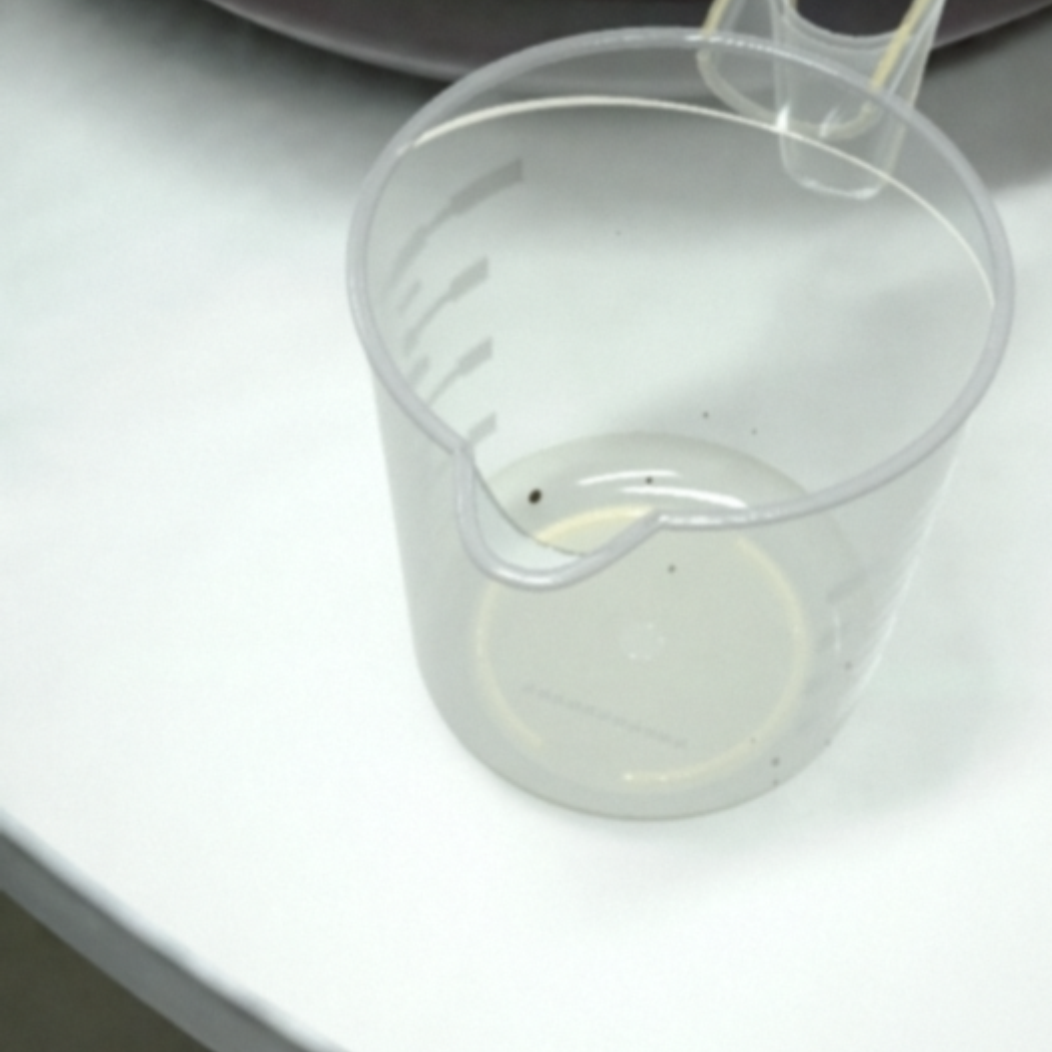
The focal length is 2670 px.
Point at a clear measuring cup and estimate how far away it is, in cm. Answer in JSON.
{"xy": [511, 235], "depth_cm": 37.4}
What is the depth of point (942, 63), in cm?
48.0
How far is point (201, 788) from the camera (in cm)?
38.1
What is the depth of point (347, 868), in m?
0.37
